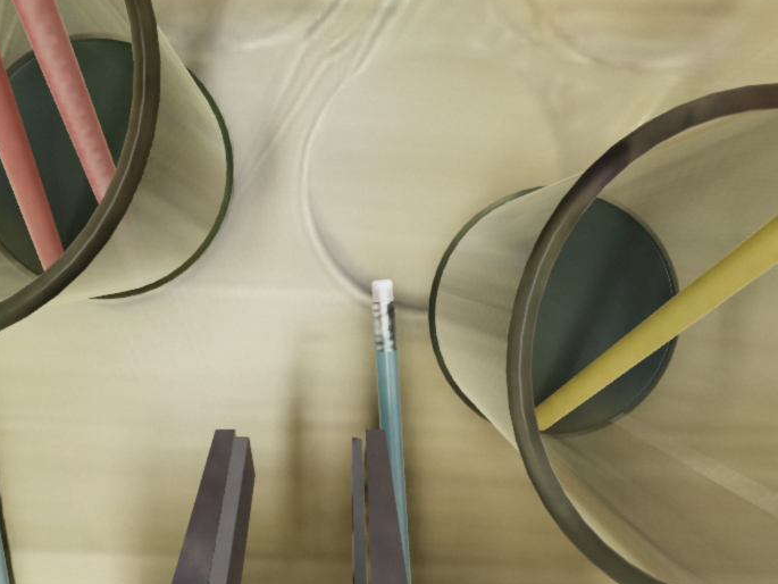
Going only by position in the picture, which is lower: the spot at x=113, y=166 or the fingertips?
the fingertips

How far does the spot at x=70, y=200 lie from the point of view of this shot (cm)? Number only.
18.6

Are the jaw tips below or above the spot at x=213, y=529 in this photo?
above

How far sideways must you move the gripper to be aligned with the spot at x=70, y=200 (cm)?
left: 7.8

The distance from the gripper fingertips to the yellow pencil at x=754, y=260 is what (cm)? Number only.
9.9

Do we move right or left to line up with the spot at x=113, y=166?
left

